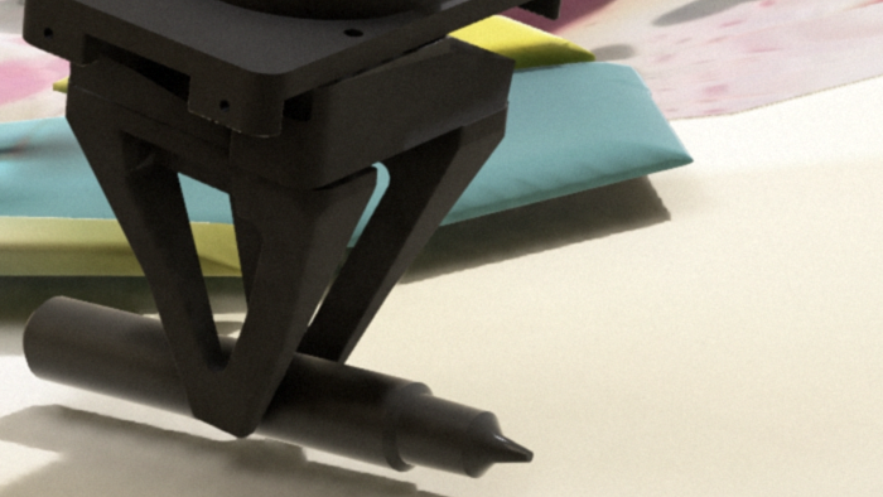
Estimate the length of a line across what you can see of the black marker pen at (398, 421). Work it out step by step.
Real size ≈ 1.9 cm
Endpoints: (387, 469), (409, 379)
Apparent size = √((409 − 387)² + (469 − 379)²) = 93 px
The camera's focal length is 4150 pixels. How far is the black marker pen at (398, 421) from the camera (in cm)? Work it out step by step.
Depth = focal length × real size ÷ apparent size = 4150 × 1.9 ÷ 93 = 84.8 cm
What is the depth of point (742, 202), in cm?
102.9
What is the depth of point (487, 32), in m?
1.082
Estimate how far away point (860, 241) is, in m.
0.996
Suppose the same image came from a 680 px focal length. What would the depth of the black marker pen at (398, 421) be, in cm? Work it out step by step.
Depth = focal length × real size ÷ apparent size = 680 × 1.9 ÷ 93 = 13.9 cm
